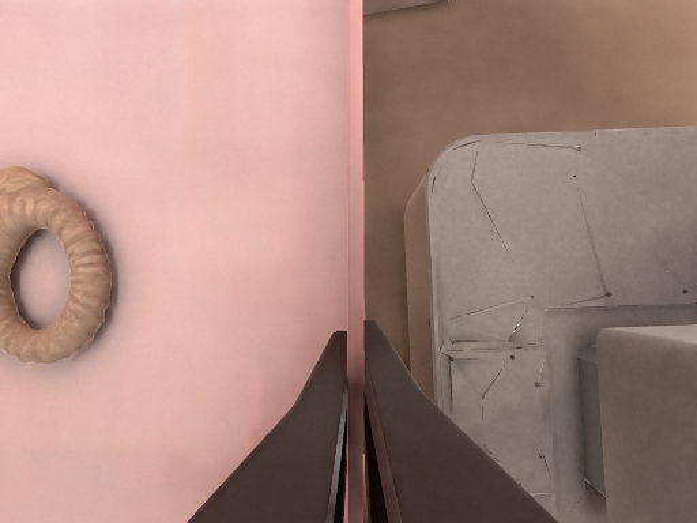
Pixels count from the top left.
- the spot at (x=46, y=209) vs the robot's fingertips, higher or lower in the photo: higher
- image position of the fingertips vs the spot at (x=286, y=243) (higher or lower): lower
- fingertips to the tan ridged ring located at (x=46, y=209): 15.0 centimeters
